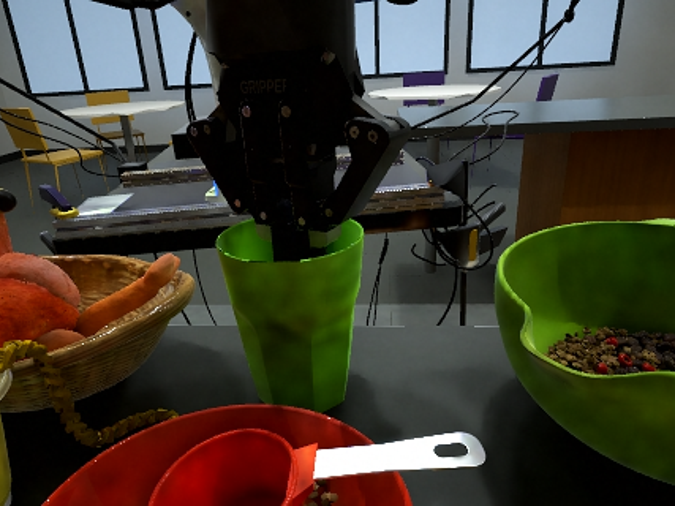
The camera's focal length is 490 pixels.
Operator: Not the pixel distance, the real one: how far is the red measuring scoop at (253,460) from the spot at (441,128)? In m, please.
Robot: As the crow flies, the red measuring scoop at (253,460) to the spot at (441,128) is 1.700 m.
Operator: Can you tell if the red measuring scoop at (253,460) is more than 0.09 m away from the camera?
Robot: Yes.
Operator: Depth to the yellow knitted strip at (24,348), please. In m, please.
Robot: The camera is separated from the yellow knitted strip at (24,348) by 0.245 m.
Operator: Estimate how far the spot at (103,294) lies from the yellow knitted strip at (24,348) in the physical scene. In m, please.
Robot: The real-world distance between the yellow knitted strip at (24,348) and the spot at (103,294) is approximately 0.167 m.
